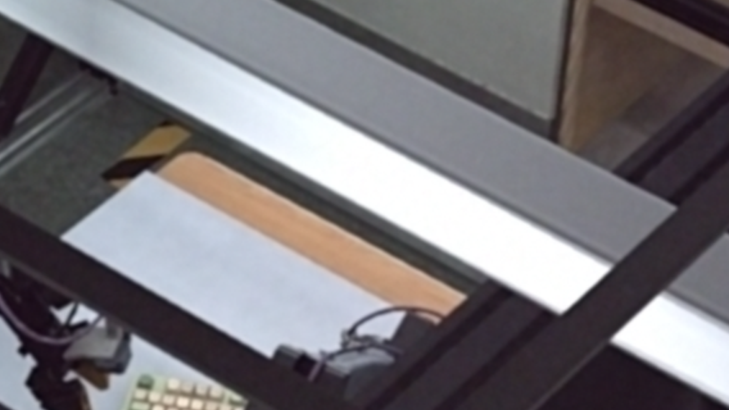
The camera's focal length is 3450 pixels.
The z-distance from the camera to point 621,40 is 5.95 m.
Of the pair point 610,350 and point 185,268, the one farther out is point 185,268.
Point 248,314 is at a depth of 4.69 m.
